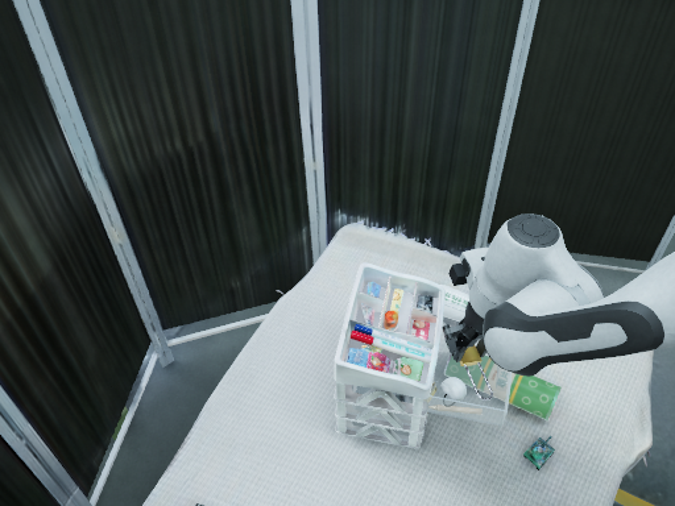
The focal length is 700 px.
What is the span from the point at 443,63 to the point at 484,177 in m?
0.495

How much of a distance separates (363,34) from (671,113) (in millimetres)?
886

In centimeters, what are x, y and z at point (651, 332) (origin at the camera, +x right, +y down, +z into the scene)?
(33.4, 8.5, 74.6)

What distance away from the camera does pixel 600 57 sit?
1.786m

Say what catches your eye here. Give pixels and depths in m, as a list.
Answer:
- red capped marker [402,349]: 1.157 m
- yellow padlock [468,361]: 1.199 m
- blue capped marker [382,336]: 1.164 m

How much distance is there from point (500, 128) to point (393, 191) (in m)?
0.351

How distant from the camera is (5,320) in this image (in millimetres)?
1407

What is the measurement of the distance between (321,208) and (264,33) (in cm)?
57.8

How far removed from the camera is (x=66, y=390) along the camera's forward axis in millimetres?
1685

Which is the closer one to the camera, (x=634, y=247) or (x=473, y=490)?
(x=473, y=490)

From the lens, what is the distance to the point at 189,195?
69.81 inches

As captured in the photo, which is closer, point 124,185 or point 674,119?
point 124,185

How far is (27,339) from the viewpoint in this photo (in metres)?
1.490

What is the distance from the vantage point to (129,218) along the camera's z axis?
1.761m

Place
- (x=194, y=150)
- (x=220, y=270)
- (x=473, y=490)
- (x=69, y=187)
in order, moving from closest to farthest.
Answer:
(x=473, y=490) → (x=69, y=187) → (x=194, y=150) → (x=220, y=270)

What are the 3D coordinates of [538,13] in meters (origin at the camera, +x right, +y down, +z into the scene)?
(0.494, -0.588, 1.724)

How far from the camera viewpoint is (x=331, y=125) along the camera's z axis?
1.759m

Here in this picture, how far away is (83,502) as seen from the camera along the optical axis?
185.9 cm
